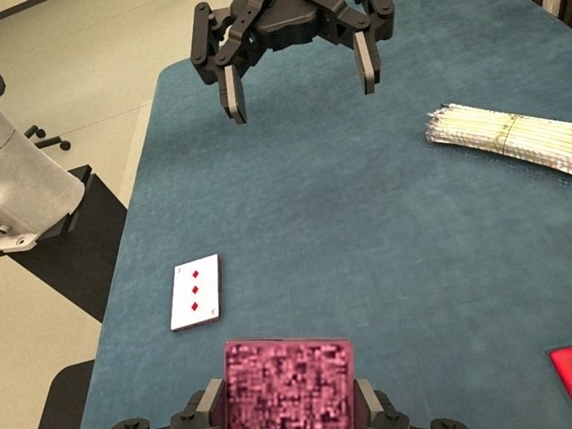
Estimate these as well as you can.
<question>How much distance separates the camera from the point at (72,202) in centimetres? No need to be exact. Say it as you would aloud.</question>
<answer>sixty-eight centimetres</answer>
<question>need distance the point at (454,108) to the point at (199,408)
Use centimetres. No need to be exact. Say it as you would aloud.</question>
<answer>fifty centimetres</answer>
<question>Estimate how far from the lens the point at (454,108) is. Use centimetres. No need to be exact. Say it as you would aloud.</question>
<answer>fifty-three centimetres</answer>
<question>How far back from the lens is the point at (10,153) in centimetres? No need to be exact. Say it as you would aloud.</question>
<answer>sixty centimetres</answer>
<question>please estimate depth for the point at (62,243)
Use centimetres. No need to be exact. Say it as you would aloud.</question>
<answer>sixty-eight centimetres</answer>
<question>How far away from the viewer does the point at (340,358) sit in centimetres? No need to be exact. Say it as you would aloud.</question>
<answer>nineteen centimetres</answer>
